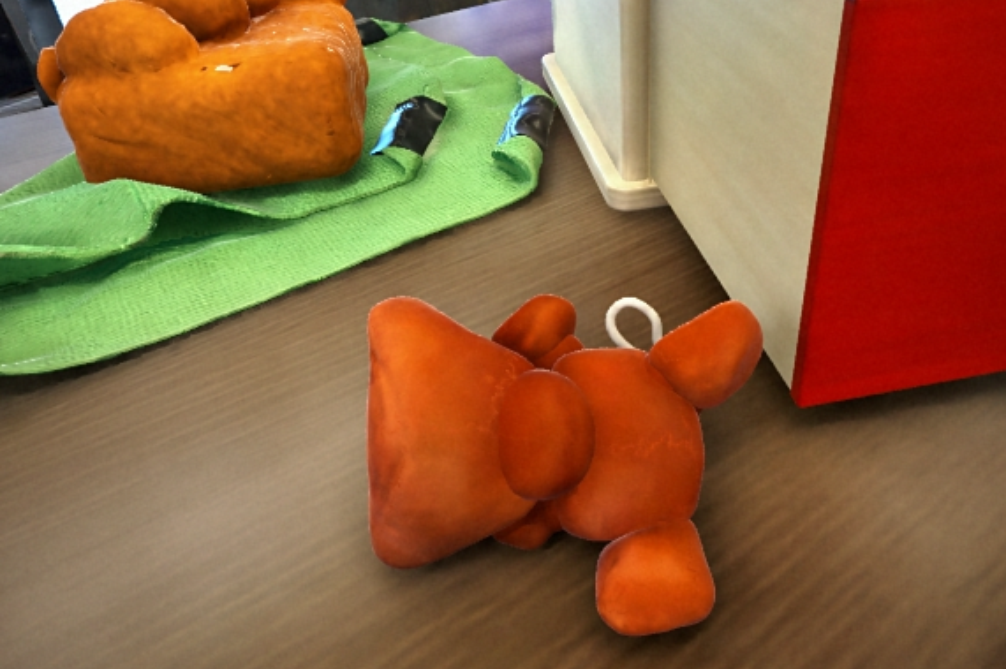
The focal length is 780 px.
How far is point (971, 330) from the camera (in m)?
0.163
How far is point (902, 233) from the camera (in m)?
0.145
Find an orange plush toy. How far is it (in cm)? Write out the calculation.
Position in the image: (582, 439)
Edge pixels: (366, 456), (704, 469)
Size in the image = √((704 − 366)² + (469 − 456)²) = 338 px
Physical size ≈ 5.9 cm
Distance = focal length × physical size ÷ size in the image = 780 × 5.9 ÷ 338 = 13.6 cm
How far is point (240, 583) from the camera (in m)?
0.149
